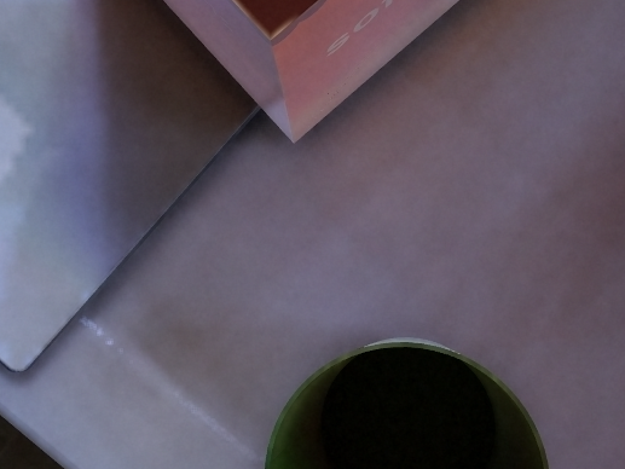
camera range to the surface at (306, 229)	385 mm.
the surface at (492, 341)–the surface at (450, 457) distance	41 mm.
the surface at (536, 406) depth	378 mm.
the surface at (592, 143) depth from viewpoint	378 mm.
